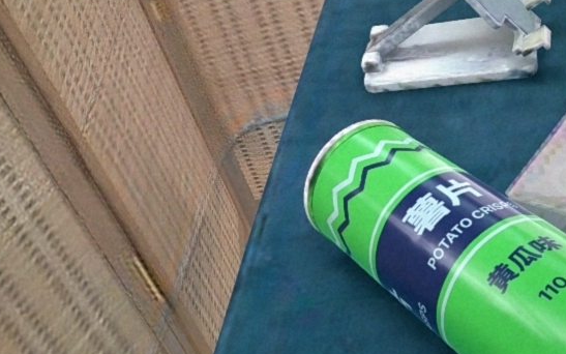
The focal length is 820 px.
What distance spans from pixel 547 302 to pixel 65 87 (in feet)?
2.195

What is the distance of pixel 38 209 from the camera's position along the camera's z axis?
0.815 metres

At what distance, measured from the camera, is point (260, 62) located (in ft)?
4.383

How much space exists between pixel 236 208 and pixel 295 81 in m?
0.311

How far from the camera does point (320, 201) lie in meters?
0.398

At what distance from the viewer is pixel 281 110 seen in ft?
4.595

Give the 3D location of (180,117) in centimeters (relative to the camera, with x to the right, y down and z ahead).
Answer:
(-16.4, -9.6, 131.7)

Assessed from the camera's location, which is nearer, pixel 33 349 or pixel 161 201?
pixel 33 349

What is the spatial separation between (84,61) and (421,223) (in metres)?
0.678

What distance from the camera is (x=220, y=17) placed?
1.289m

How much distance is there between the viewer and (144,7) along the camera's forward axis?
1.272 metres

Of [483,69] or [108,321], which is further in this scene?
[108,321]

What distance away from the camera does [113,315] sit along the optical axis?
923 mm

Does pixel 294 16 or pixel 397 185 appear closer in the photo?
pixel 397 185

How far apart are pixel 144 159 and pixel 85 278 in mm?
222

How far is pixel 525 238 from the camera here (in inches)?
12.54

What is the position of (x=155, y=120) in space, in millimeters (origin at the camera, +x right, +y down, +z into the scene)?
(-181, -80, 1165)
